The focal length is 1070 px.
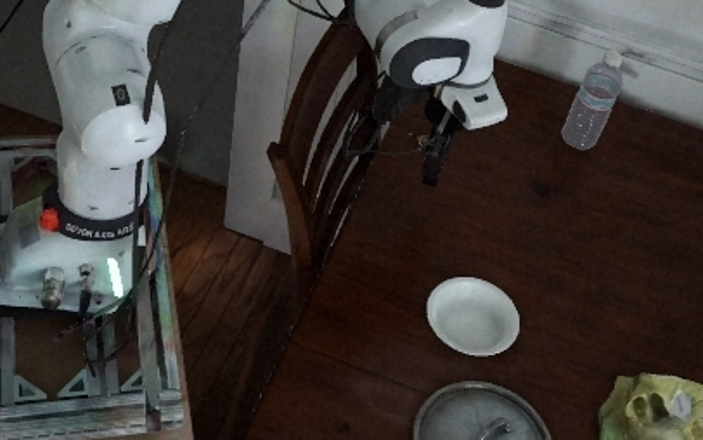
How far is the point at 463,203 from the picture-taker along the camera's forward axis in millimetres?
1727

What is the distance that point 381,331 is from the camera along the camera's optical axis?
5.040 ft

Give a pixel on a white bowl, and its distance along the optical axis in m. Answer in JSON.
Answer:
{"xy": [452, 307], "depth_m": 1.579}

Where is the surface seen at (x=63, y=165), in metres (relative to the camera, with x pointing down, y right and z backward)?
(-0.066, -0.347, -1.293)

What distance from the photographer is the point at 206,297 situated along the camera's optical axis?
8.084ft

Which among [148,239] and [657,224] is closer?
[148,239]

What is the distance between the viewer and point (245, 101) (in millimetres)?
2294

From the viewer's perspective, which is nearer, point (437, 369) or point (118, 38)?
point (118, 38)

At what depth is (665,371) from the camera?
156.5 centimetres

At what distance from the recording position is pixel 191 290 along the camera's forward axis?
2.470 m

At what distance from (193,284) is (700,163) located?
117.9cm

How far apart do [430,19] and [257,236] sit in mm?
1299

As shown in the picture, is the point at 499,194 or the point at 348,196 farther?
the point at 348,196

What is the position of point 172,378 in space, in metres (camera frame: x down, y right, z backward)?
(0.202, -0.228, -1.375)

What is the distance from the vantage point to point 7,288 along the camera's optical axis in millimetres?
1409

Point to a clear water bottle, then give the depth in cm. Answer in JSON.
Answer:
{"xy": [580, 134], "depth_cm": 182.3}

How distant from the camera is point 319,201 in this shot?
1.734m

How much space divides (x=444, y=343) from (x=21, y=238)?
0.598 meters

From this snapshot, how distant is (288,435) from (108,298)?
0.298 m

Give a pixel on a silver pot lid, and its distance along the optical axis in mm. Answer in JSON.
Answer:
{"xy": [504, 433], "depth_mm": 1440}
